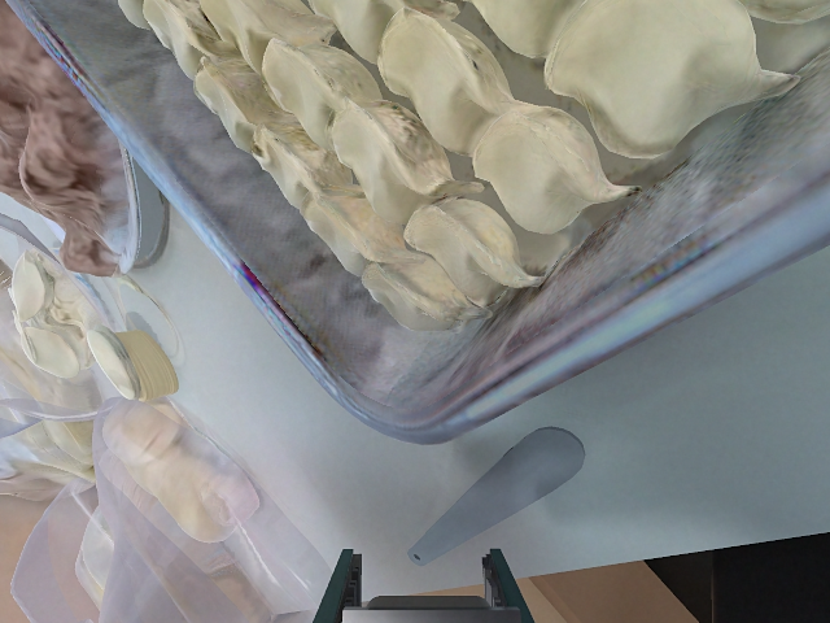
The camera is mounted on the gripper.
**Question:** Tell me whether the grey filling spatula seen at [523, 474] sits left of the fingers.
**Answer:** no

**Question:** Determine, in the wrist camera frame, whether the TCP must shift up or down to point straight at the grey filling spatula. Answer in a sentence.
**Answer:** To be aimed dead at the grey filling spatula, I should move in my camera view up.

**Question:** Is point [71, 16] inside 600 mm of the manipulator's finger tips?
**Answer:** yes

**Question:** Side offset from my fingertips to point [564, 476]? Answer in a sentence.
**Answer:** The left-right offset of point [564, 476] with respect to the end effector is 58 mm to the right.

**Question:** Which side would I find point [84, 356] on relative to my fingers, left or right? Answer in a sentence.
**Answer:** To bring the tool in line with point [84, 356], nudge it left.

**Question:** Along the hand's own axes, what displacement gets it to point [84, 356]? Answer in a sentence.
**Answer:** The fingertips will meet point [84, 356] after a gripper-frame move of 344 mm to the left, 59 mm up and 258 mm forward.

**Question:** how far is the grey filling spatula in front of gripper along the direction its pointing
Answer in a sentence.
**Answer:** The approach depth from the fingertips to the grey filling spatula is about 24 mm.

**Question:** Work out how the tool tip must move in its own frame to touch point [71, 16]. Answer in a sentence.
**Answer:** In the gripper frame, the offset from the fingertips to point [71, 16] is 141 mm to the left, 221 mm up and 8 mm forward.

